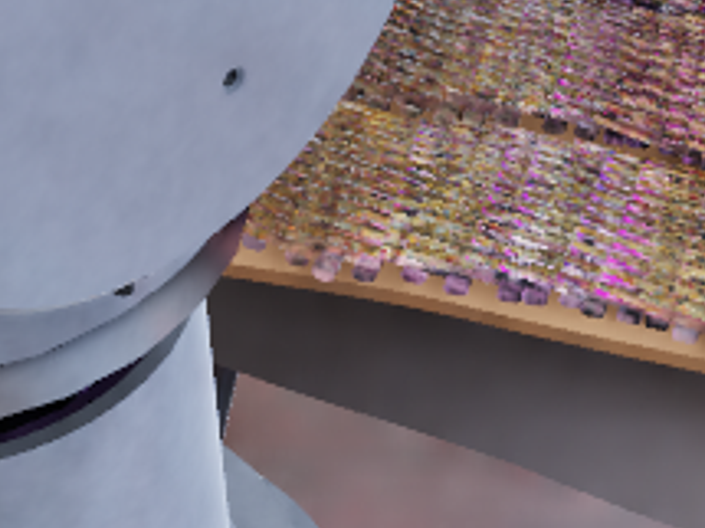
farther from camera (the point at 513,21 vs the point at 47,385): point at 513,21
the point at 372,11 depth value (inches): 12.8
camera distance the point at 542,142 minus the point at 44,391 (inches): 10.6
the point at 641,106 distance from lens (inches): 24.6
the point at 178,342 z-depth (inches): 15.2
